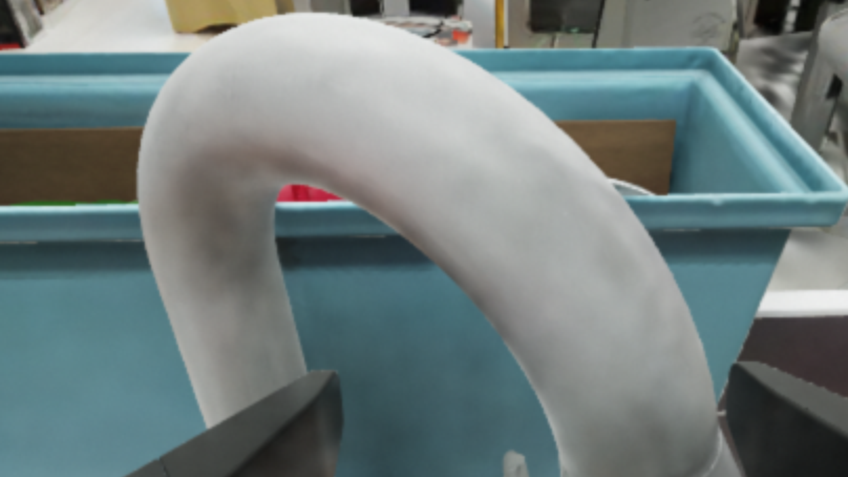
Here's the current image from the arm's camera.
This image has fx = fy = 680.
In the end effector frame, what up/down move lines me up with the spot at (519,78)? I need it in inches. Just the number. Count up as positive.
1.6
What depth would a depth sensor at the camera report for the spot at (519,78)? I need it in inches. Just the number.
8.7
how much do we translate the arm in the plane at right angles to the fingers to target the spot at (838,213)
I need it in inches. Just the number. Positive means right and up.
[2.6, 0.8]
Estimate how much forward motion is left before the fingertips draw even with the spot at (838,213). I need it in inches. Just the number.
1.6
